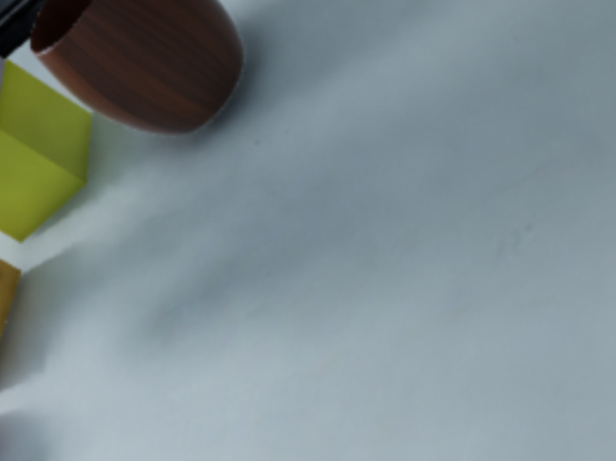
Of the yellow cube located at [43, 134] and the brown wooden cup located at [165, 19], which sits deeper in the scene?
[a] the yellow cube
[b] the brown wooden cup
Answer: a
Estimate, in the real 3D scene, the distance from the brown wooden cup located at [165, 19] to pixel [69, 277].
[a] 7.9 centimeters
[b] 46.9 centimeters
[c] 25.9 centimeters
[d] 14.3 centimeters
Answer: d
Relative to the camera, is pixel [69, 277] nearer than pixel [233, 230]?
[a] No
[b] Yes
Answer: a
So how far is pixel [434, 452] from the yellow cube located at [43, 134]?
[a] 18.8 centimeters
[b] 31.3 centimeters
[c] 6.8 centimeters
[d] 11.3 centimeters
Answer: b
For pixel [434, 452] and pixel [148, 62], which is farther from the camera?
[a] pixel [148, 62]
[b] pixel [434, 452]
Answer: a
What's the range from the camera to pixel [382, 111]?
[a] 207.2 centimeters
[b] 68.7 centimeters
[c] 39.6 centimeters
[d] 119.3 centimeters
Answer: c
